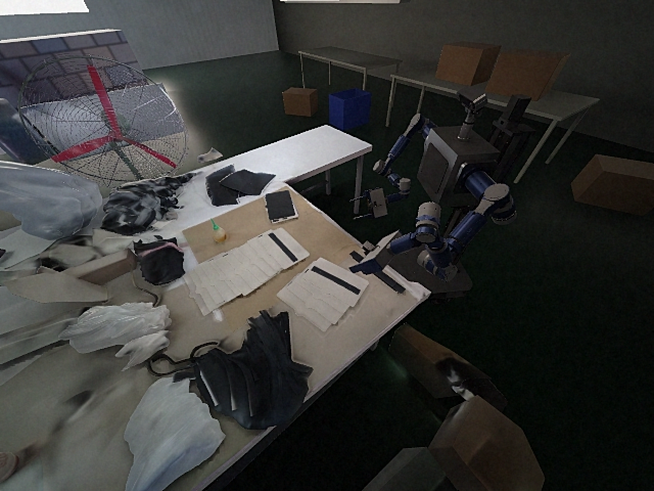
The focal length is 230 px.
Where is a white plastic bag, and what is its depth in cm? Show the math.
Pixel: (164, 445)
Edges: (137, 406), (184, 473)
Apparent span = sqrt((184 - 137)^2 + (473 - 406)^2) = 82 px
Actual span: about 24.8 cm
Distance from the camera = focal length * actual span / apparent span = 230 * 24.8 / 82 = 69.6 cm
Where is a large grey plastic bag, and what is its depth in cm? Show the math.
Pixel: (63, 203)
Edges: (41, 238), (53, 168)
Apparent span = sqrt((53 - 41)^2 + (238 - 168)^2) = 71 px
Actual span: about 39.1 cm
Distance from the camera = focal length * actual span / apparent span = 230 * 39.1 / 71 = 126.7 cm
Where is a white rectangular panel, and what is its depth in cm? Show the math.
Pixel: (337, 279)
Edges: (309, 269), (361, 295)
Apparent span = sqrt((361 - 309)^2 + (295 - 269)^2) = 58 px
Actual span: about 27.7 cm
Distance from the camera = focal length * actual span / apparent span = 230 * 27.7 / 58 = 109.8 cm
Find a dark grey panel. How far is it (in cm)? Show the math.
Pixel: (281, 204)
Edges: (265, 207), (292, 202)
Apparent span = sqrt((292 - 265)^2 + (207 - 202)^2) = 27 px
Actual span: about 16.8 cm
Distance from the camera = focal length * actual span / apparent span = 230 * 16.8 / 27 = 143.1 cm
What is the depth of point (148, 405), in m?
0.73
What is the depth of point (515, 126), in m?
0.97
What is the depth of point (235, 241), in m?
1.28
